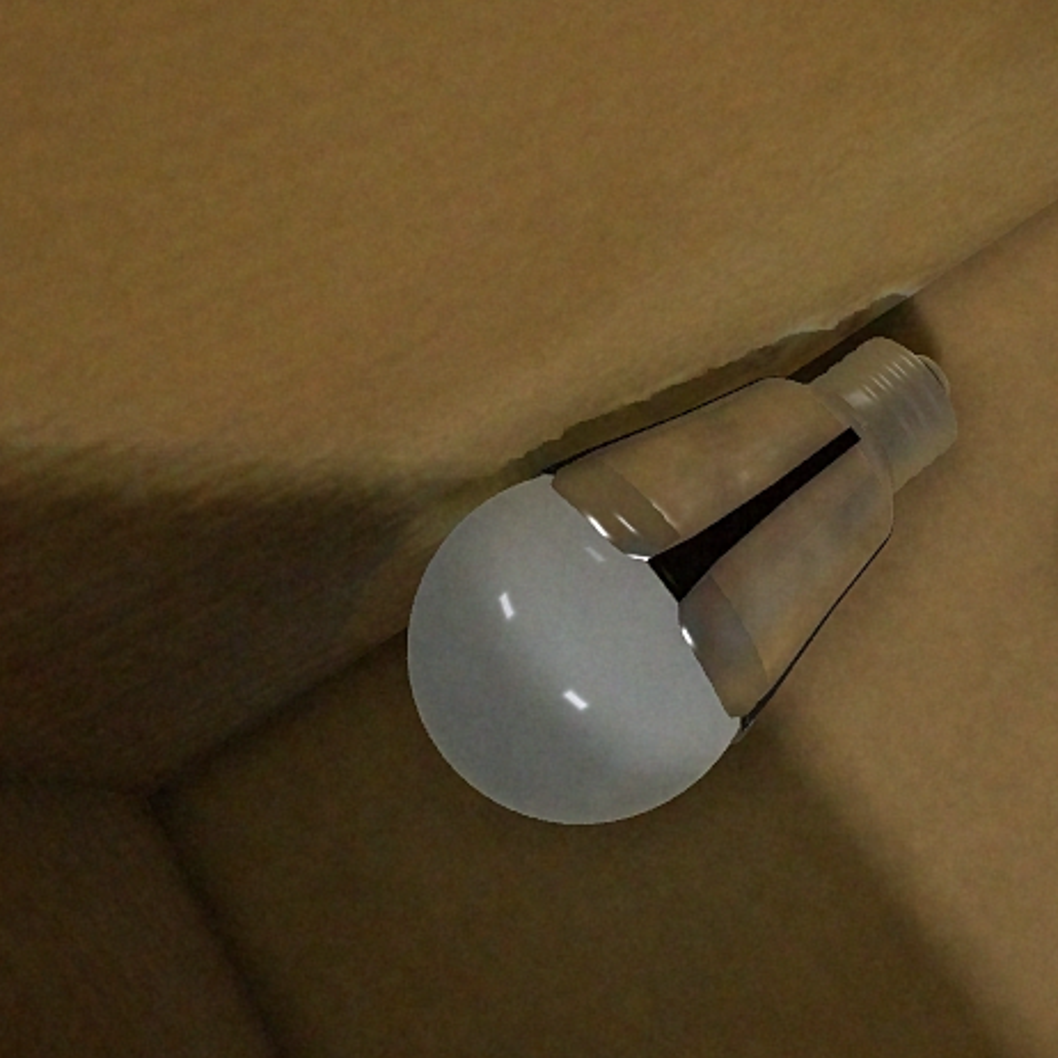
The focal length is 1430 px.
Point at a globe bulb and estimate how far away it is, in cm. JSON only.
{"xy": [619, 688], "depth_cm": 21.6}
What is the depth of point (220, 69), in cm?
14.1
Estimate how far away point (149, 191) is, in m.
0.148
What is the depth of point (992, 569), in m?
0.269
